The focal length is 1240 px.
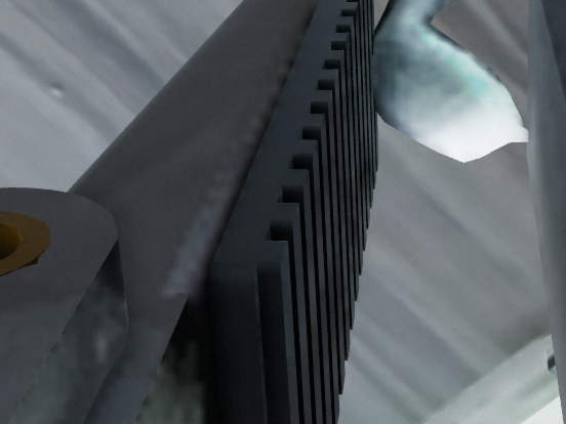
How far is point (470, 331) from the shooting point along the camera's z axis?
284 mm

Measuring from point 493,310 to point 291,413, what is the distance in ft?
0.749

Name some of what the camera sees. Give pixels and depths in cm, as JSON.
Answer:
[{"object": "tiny white scrap", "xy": [471, 97], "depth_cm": 10.9}]

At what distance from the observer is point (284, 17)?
0.087m

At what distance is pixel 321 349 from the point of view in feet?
0.230

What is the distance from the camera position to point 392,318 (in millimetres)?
285

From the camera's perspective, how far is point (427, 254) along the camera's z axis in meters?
0.277

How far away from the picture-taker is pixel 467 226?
0.894ft

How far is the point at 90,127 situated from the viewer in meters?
0.275

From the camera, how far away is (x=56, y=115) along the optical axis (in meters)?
0.275

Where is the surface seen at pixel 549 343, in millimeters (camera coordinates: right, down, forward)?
(63, 31, 289)

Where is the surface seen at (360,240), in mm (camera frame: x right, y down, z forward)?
(6, 2, 96)

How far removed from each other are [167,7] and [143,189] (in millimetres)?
205
